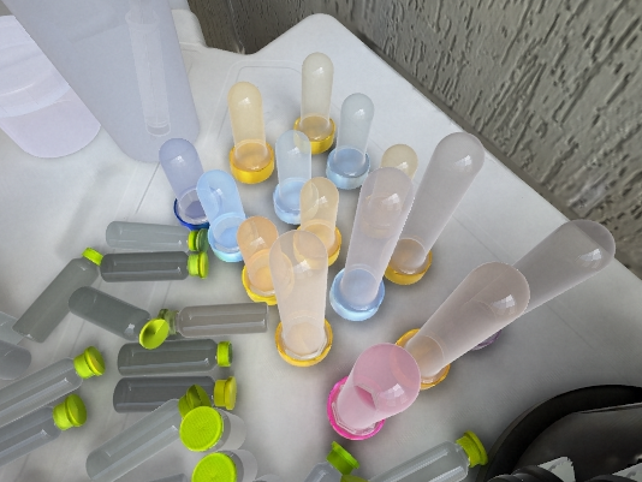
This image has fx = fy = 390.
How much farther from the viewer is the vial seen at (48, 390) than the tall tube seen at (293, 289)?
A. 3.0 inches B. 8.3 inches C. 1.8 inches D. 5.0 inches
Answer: A
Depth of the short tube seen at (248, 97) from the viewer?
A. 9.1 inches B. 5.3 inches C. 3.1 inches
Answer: A
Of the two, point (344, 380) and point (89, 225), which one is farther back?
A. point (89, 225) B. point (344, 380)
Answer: A
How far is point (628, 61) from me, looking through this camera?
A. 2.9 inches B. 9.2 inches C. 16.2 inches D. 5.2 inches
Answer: B
